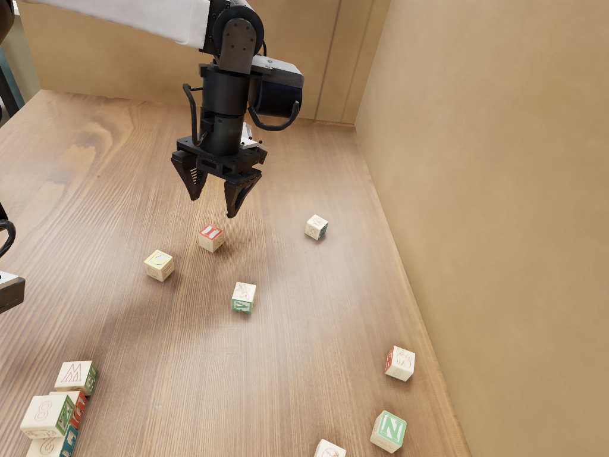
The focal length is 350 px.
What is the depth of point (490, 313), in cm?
41.0
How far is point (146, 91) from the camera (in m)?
0.89
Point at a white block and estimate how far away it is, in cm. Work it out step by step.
Position in the image: (398, 356)
Opposite edges: (395, 377), (405, 349)
Size in the image = √((405 − 395)² + (377 − 349)²) = 30 px
Real size ≈ 3.9 cm
Distance = focal length × real size ÷ size in the image = 350 × 3.9 ÷ 30 = 45.5 cm
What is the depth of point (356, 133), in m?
0.96
